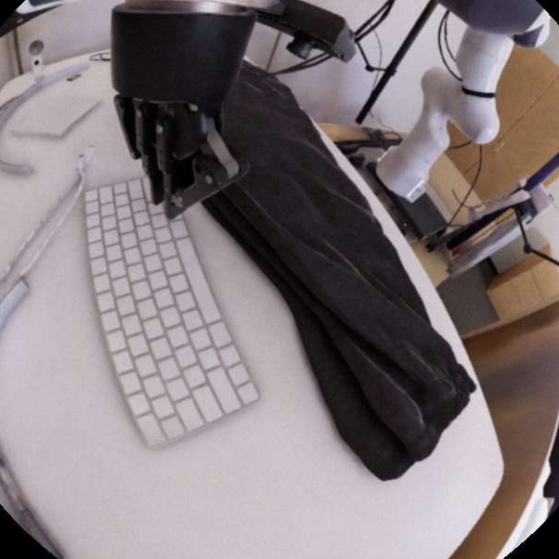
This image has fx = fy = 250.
**Question:** Can you tell how far the monitor stand located at (13, 292) is from the camera (mm)? Number only.
**Answer:** 153

**Question:** How far is it from the black trousers located at (364, 379) over to the white keyboard located at (175, 363) (mm)? Number only.
**Answer:** 166

**Question:** Give the depth of the spot at pixel (32, 226) relative to the camera. [mm] Number only.
**Answer:** 194

**Question:** Find the depth of the white keyboard located at (175, 363). [mm] Number only.
**Answer:** 198

**Question:** Where along the depth axis is the spot at pixel (129, 331), counting from the camera (mm)? Number only.
**Answer:** 192

**Question:** Please give distance of the spot at pixel (361, 445) from the monitor stand located at (13, 292). [mm] Number only.
**Answer:** 376

**Question:** Report the depth value at the black trousers located at (364, 379). [mm] Number only.
**Answer:** 209

**Question:** What distance separates the spot at pixel (348, 214) from the camera (mm)? Number only.
**Answer:** 284

